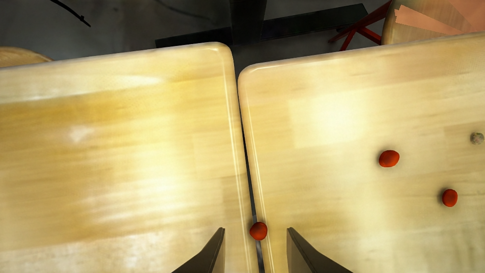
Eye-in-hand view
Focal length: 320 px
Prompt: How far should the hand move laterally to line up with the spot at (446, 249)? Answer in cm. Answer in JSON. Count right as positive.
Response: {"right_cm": 10.3}

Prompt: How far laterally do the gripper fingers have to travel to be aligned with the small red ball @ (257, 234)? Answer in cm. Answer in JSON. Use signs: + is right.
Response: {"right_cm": 0.2}

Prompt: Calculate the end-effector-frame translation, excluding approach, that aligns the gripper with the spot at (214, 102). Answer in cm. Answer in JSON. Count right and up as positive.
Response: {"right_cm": -2.1, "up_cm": 6.3}

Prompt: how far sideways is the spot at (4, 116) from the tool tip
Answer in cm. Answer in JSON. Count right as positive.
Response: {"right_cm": -13.4}

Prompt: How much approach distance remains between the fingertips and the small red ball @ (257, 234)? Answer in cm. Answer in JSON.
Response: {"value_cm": 2.5}

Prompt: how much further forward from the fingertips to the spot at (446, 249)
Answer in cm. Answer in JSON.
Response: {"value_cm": 2.8}

